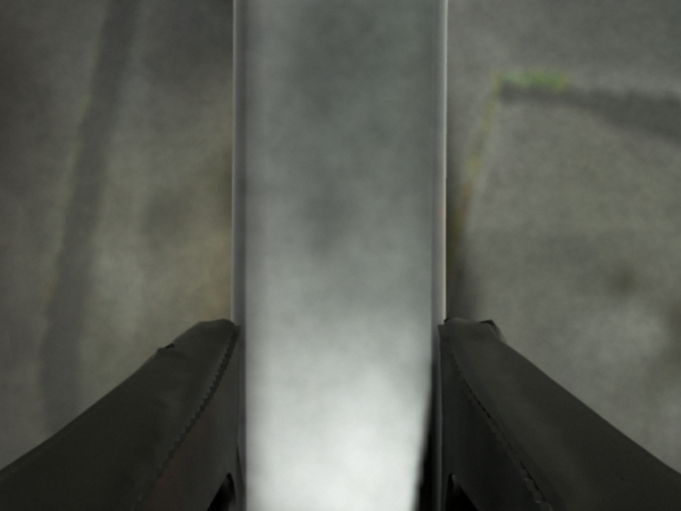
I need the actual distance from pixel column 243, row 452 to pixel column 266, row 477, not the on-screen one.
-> 0.3 centimetres
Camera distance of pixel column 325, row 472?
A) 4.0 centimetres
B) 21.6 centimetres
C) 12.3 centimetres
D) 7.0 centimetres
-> D
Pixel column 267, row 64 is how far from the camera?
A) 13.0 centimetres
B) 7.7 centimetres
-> B
